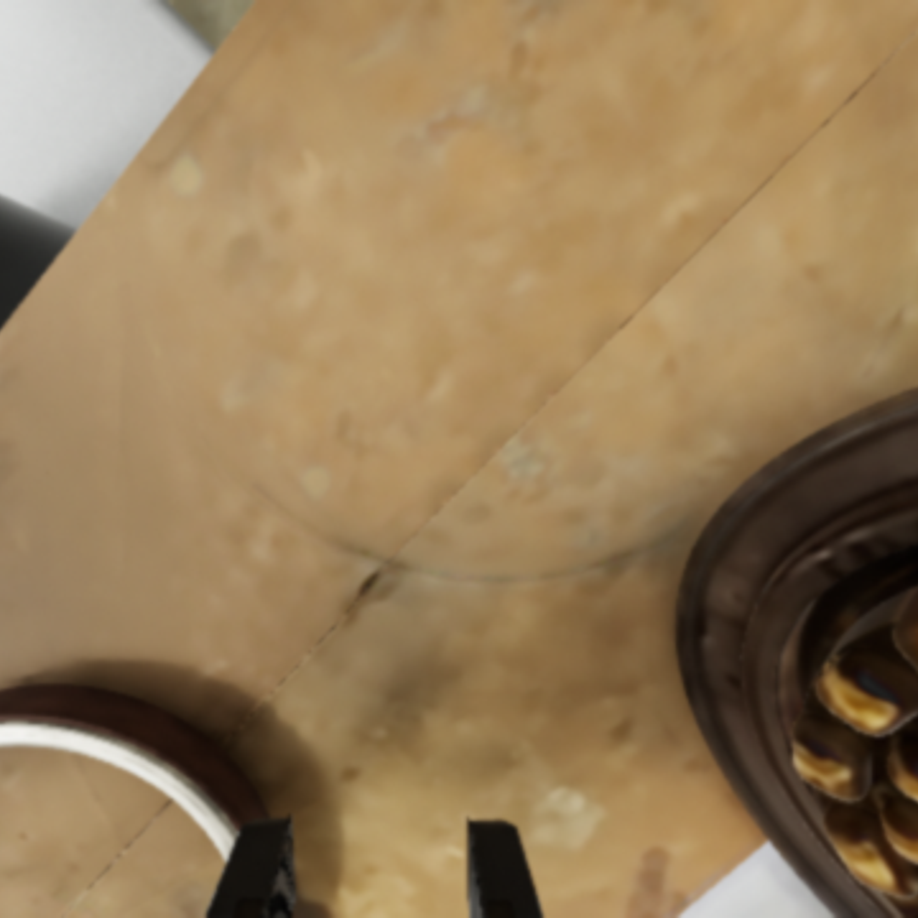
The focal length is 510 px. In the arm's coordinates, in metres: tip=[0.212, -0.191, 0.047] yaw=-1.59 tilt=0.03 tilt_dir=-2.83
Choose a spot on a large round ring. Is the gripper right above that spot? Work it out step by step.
Large round ring: pixel (161, 750)
Where the gripper would land: (388, 610)
Offset right in the picture ≈ -0.077 m
Offset up in the picture ≈ -0.042 m
Picture right, in the arm's axes = (cos(yaw), sin(yaw)) = (cos(-1.59), sin(-1.59)) = (-0.019, -1.000)
Picture up, in the arm's axes = (-sin(yaw), cos(yaw)) = (1.000, -0.019)
Move = offset right × picture right + offset up × picture up = -0.077 × (-0.019, -1.000) + (-0.042) × (1.000, -0.019) = (-0.041, 0.078) m
Goal = tip + move = (0.212, -0.191) + (-0.041, 0.078) = (0.171, -0.113) m
Length of the move = √((-0.041)² + 0.078²) = 0.088 m
Lined up (within 0.02 m)? 0.088 ≥ 0.02, so no
